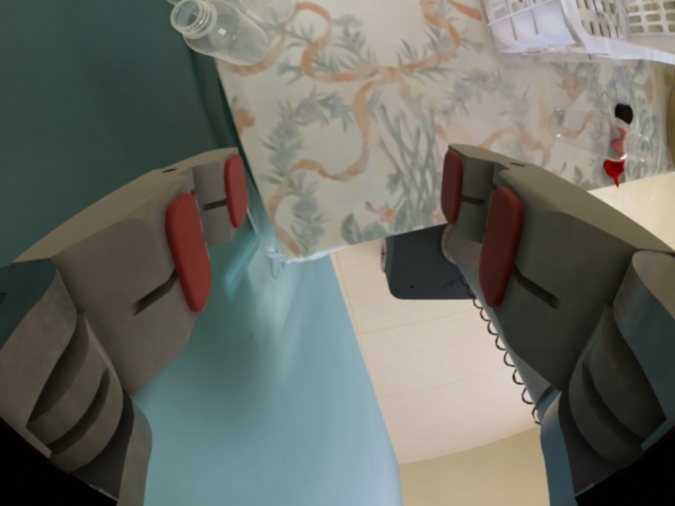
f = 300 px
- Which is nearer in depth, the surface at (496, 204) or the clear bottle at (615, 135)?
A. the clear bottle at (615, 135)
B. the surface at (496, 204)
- B. the surface at (496, 204)
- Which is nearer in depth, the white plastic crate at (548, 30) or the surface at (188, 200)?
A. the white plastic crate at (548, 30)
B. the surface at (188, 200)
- B. the surface at (188, 200)
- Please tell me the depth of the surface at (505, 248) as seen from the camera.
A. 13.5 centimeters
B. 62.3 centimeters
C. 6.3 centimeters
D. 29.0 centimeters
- C. 6.3 centimeters
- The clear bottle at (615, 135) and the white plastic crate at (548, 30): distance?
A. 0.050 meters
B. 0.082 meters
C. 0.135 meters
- C. 0.135 meters
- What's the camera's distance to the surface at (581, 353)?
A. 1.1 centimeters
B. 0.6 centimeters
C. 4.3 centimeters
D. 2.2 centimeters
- C. 4.3 centimeters
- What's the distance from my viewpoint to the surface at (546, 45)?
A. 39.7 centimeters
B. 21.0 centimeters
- B. 21.0 centimeters
